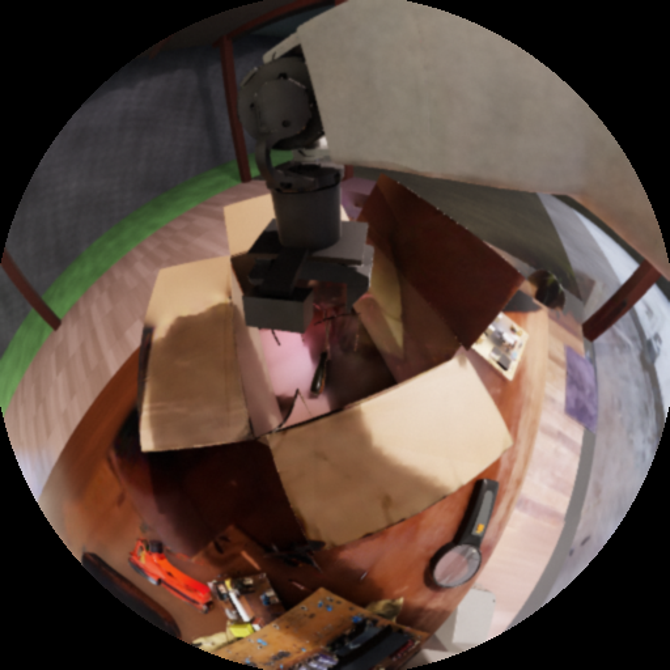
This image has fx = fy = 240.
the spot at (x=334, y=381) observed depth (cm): 39.9
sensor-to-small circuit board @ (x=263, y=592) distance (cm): 18.4
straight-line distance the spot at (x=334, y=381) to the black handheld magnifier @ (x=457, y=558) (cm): 36.2
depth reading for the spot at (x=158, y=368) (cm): 18.2
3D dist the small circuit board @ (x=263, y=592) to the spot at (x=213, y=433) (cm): 29.8
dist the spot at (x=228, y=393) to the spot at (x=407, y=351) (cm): 24.5
